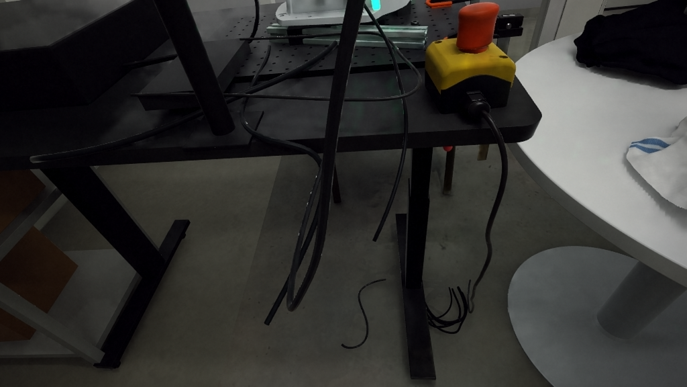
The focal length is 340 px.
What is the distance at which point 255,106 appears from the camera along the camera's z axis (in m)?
0.448

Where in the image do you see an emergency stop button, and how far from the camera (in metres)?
[471,80], 0.352 metres

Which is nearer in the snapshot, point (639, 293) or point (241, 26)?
point (241, 26)

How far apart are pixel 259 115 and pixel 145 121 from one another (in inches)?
6.55

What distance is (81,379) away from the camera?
41.73 inches

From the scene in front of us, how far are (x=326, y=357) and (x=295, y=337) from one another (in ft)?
0.400

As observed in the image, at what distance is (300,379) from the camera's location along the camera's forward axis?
0.994 metres

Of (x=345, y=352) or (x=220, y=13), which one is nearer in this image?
(x=220, y=13)

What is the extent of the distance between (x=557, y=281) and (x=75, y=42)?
1.367 meters

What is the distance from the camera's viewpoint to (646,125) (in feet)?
1.815

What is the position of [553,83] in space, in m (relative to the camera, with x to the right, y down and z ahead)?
(0.427, -0.223, 0.684)

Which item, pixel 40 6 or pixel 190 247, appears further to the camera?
pixel 190 247

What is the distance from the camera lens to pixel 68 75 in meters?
0.480

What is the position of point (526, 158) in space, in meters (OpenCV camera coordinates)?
(0.291, -0.055, 0.533)

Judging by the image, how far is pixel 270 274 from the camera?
4.197 ft

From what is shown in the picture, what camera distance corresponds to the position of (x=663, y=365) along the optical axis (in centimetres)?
90.7

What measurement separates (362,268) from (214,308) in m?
0.549

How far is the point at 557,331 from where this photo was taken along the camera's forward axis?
1000 millimetres
